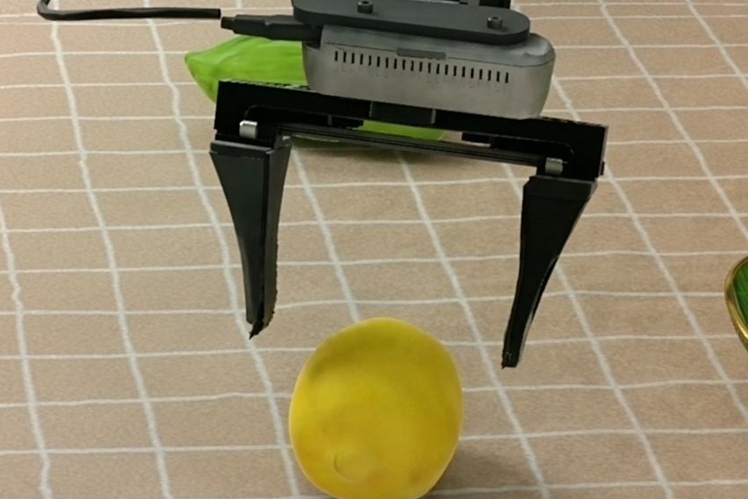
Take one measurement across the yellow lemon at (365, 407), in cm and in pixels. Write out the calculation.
Actual size ≈ 6.3 cm
Opposite edges: (294, 390), (460, 432)
Size in the image = √((460 - 294)² + (432 - 390)²) = 171 px
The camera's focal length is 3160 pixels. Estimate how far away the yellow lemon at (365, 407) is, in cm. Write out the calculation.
Depth = focal length × actual size / size in the image = 3160 × 6.3 / 171 = 116.4 cm
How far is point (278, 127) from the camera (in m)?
1.170
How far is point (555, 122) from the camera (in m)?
1.146
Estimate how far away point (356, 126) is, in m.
1.161
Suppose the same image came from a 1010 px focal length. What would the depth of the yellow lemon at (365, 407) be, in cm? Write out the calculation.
Depth = focal length × actual size / size in the image = 1010 × 6.3 / 171 = 37.2 cm
